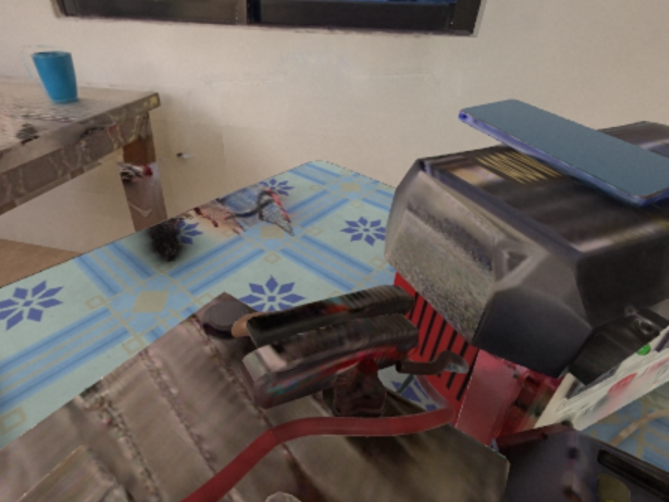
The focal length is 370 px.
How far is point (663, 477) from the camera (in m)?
0.16
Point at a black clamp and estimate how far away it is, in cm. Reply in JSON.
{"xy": [323, 338], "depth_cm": 12.8}
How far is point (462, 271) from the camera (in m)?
0.23
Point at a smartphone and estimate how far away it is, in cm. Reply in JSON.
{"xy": [618, 168], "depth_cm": 26.2}
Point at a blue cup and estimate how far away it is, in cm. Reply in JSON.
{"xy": [61, 67], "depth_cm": 93.9}
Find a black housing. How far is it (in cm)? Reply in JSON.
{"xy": [526, 235], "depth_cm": 20.7}
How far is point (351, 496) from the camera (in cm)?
11.1
